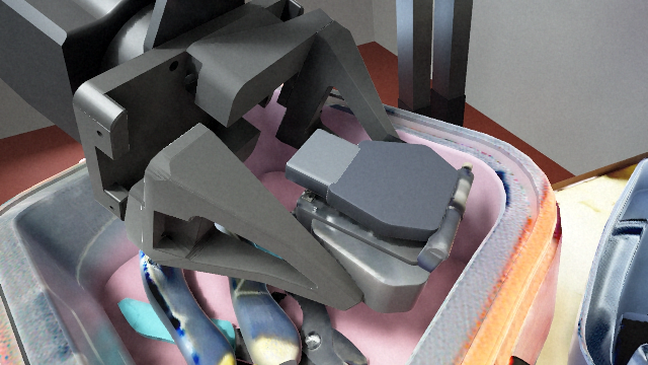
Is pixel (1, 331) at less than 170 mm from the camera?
Yes.
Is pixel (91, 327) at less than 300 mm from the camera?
Yes.
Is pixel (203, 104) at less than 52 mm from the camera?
No.
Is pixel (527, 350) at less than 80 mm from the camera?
No.
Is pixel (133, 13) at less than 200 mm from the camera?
Yes.
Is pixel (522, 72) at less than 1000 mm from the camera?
No.
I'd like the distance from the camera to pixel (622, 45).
1136 mm.
